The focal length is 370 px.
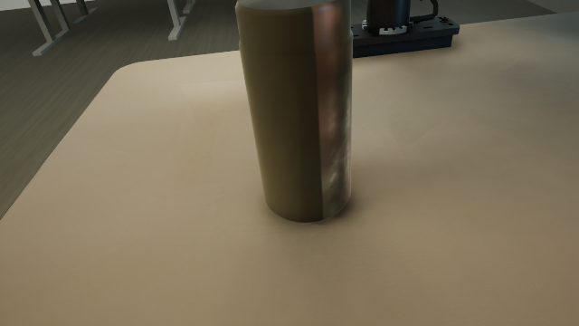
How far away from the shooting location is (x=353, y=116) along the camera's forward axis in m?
0.42

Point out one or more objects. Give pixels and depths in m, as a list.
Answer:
- metallic flask (293, 145): 0.248 m

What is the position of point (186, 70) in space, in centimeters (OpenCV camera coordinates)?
(-15.8, -14.3, 57.6)

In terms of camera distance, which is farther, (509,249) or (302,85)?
(509,249)

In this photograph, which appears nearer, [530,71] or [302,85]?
[302,85]

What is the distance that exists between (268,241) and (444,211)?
0.14 metres

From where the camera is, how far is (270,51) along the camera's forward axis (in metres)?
0.21

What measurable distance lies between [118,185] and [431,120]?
323 millimetres

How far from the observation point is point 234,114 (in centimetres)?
44.7

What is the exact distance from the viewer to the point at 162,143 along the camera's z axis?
408 millimetres

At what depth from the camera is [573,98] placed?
41.0cm

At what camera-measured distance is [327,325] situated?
22.3 cm

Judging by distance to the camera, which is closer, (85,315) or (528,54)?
(85,315)

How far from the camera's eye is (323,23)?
0.21m

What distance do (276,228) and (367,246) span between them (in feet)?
0.23

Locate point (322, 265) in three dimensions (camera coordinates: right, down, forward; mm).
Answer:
(23, 71, 259)

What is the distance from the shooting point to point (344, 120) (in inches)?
9.95

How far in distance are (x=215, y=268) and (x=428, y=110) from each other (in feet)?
0.94
